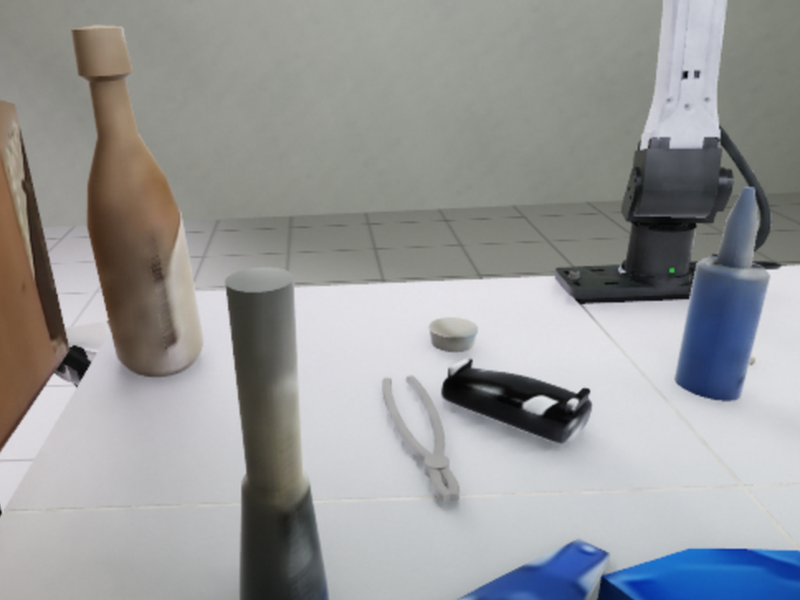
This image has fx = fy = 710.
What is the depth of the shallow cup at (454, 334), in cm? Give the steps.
True span ~ 4.2 cm
Edge pixels: (429, 334), (475, 334)
Span in pixels = 475 - 429 = 46 px
Depth = focal length * true span / span in pixels = 710 * 4.2 / 46 = 64.8 cm
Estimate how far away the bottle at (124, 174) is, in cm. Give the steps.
True span ~ 29.7 cm
Edge pixels: (95, 24), (165, 376)
Span in pixels = sqrt((165 - 95)**2 + (376 - 24)**2) = 359 px
Depth = focal length * true span / span in pixels = 710 * 29.7 / 359 = 58.7 cm
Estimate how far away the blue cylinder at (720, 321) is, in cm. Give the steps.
True span ~ 16.8 cm
Edge pixels: (703, 396), (753, 186)
Span in pixels = sqrt((753 - 703)**2 + (396 - 186)**2) = 216 px
Depth = focal length * true span / span in pixels = 710 * 16.8 / 216 = 55.2 cm
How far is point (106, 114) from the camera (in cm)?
58.0
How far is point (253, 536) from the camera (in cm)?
35.2
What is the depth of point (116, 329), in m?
0.648
